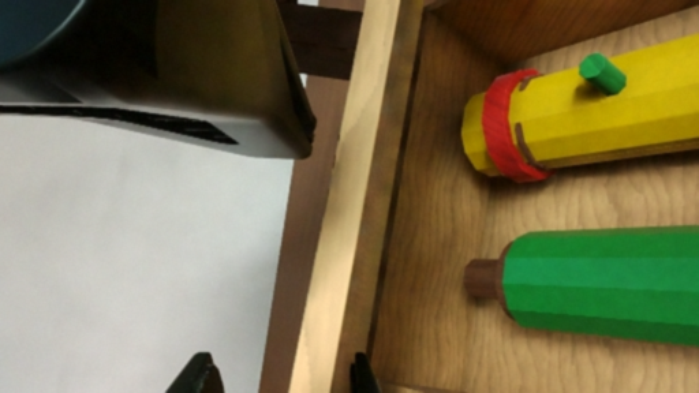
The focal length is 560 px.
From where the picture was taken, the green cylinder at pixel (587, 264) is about 8.2 inches away.
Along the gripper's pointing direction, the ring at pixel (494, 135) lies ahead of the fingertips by 5.7 inches.
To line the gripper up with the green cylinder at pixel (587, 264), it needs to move 4.0 inches right.
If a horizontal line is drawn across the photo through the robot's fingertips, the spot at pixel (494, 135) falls above it.
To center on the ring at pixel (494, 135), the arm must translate right.
